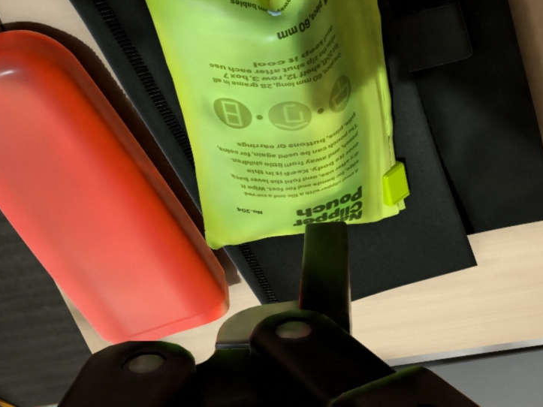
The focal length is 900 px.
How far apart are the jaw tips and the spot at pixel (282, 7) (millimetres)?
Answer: 83 millimetres in a straight line.
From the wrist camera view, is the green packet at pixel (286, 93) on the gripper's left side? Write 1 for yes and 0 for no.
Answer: 1
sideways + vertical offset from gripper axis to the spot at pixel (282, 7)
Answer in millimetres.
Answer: It's 51 millimetres to the left and 37 millimetres up.
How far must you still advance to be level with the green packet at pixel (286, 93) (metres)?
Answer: Approx. 0.056 metres.
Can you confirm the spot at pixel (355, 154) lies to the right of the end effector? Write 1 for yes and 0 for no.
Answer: 0
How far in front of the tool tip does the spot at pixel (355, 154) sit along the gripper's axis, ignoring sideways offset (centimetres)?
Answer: Still 7.6 centimetres.
